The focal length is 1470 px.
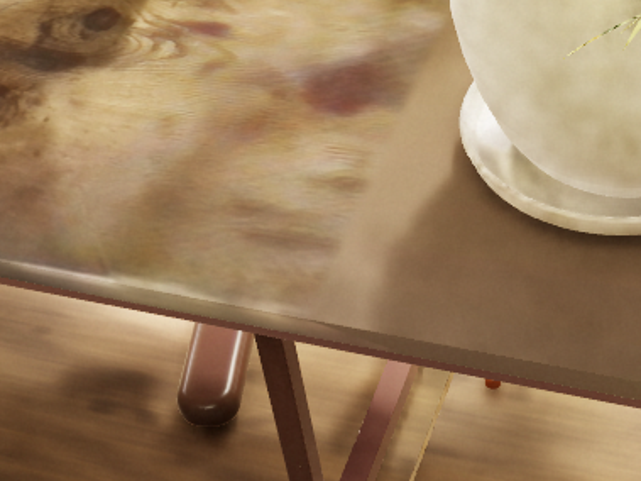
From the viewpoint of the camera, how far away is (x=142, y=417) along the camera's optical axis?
1153mm

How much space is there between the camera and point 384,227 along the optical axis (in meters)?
0.814

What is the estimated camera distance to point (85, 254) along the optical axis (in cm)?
83.0

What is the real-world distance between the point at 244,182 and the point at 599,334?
22.9 cm

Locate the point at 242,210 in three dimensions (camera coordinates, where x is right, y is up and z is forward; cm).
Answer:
(-4.4, 1.7, 83.8)

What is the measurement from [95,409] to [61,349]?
0.076 meters

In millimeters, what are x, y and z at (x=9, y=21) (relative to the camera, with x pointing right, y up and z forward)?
(-212, 149, 998)

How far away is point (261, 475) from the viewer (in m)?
1.100

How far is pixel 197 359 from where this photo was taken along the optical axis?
1151 mm

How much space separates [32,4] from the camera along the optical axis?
1.008 meters

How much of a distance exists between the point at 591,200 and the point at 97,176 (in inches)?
11.33

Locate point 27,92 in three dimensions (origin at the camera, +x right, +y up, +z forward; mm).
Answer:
(-188, 95, 941)

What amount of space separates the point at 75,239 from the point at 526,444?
40.0cm

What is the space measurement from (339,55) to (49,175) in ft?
0.639

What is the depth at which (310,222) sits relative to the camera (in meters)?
0.825

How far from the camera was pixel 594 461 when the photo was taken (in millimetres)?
1054

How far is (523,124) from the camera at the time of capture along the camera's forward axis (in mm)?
753
